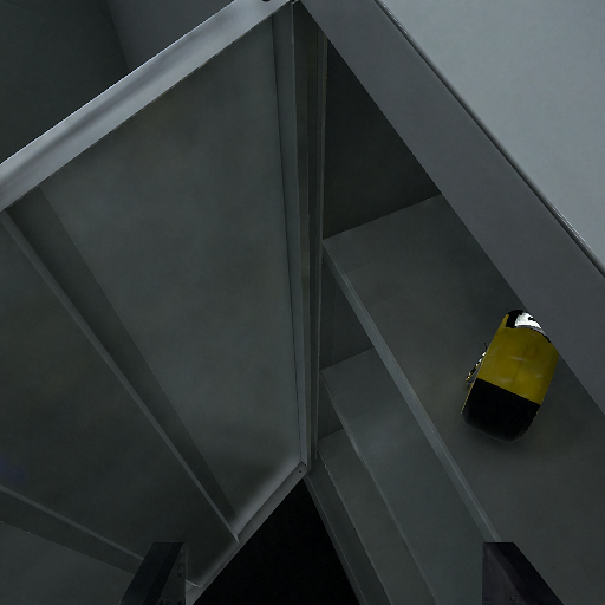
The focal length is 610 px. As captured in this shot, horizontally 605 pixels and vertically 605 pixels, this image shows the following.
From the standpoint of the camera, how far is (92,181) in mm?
283

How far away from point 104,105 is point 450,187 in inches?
5.68

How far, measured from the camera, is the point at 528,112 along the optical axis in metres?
0.186

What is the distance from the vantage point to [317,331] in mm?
656

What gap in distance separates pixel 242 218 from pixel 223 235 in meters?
0.018

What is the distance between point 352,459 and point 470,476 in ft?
2.108

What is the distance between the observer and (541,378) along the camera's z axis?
0.405m

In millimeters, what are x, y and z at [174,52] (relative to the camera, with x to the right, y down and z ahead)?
(-56, -109, 268)

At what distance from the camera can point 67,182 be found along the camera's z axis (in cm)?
27.2

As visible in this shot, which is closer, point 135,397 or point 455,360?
point 135,397

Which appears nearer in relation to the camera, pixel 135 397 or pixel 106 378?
pixel 106 378

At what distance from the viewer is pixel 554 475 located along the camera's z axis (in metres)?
0.456

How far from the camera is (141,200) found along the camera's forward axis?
0.318m

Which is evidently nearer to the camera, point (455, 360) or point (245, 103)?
point (245, 103)

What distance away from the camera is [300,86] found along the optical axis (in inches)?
12.93

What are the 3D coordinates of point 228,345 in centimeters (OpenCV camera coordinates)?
(-6.3, 3.7, 52.2)

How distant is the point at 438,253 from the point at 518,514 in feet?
0.750
